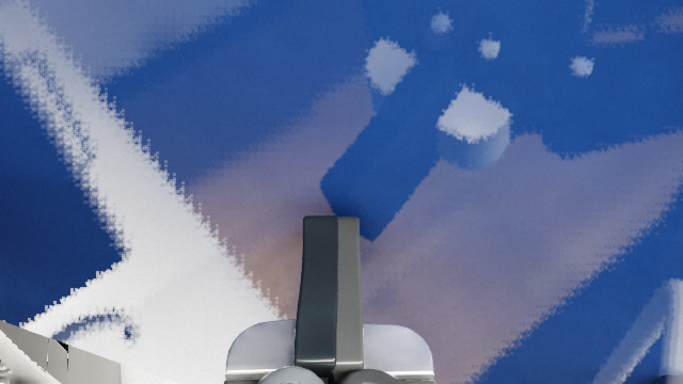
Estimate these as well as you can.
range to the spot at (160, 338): 265 mm
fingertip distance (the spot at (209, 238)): 43 mm
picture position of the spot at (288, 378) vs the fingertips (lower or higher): Lower
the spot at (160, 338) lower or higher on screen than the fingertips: Lower
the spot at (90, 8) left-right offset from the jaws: Left: 41 mm
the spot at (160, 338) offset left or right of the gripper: Left: 67 mm
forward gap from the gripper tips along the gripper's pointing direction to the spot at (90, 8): 6 mm
